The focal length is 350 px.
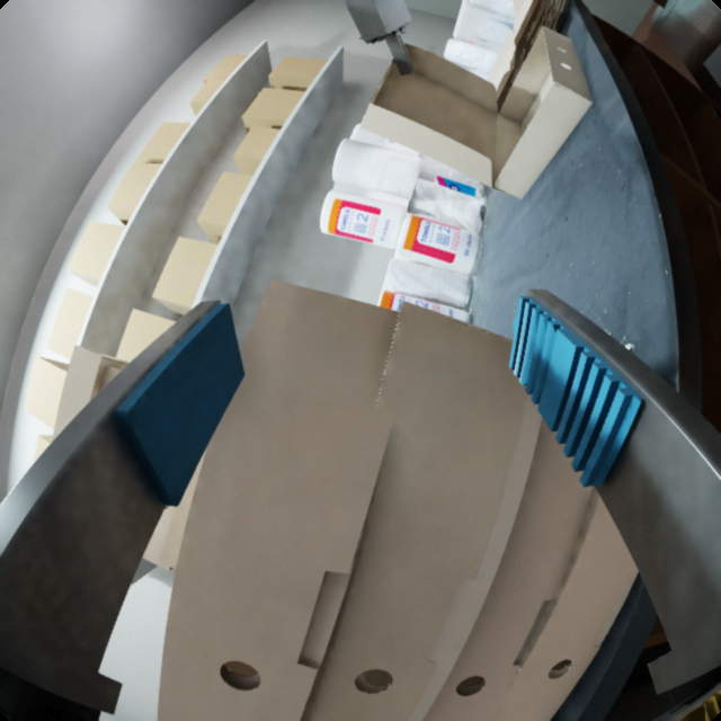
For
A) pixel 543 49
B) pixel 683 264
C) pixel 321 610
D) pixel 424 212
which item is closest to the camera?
pixel 321 610

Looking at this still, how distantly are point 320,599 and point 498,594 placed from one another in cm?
8.6

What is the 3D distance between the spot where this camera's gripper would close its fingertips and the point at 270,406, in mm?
52

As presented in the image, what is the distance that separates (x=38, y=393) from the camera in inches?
33.96

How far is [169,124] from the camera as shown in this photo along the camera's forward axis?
1119 mm

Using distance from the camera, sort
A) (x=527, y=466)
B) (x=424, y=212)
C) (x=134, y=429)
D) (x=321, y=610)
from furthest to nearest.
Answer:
(x=424, y=212), (x=527, y=466), (x=321, y=610), (x=134, y=429)

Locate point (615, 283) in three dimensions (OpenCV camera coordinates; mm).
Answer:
(218, -66, 236)

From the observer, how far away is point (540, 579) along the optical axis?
0.13 meters

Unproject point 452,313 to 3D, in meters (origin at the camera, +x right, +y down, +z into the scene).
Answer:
(0.179, -0.091, 0.658)

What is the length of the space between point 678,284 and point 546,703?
289mm

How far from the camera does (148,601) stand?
0.95 metres

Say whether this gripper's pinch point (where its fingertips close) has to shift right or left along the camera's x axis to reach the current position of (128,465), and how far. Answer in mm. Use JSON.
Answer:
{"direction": "left", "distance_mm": 40}

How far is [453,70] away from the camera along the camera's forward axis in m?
0.51

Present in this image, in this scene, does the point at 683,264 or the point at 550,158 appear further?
the point at 550,158

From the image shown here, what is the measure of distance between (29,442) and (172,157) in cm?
136.7

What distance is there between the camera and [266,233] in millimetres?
1213

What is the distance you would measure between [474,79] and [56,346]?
4.894ft

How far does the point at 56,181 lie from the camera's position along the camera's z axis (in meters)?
1.03

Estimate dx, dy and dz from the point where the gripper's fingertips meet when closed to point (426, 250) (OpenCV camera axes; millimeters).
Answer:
(142, -237, 647)

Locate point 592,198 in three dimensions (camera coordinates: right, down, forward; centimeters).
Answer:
(25.0, -17.4, 28.8)

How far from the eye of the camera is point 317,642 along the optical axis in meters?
0.10

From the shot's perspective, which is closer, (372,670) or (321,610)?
(321,610)

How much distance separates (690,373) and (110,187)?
198.2 centimetres

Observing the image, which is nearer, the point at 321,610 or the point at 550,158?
the point at 321,610

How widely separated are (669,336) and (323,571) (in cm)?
24.1

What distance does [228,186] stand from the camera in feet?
3.38

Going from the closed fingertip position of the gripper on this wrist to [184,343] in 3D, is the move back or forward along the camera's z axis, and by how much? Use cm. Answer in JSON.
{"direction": "back", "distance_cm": 2.5}
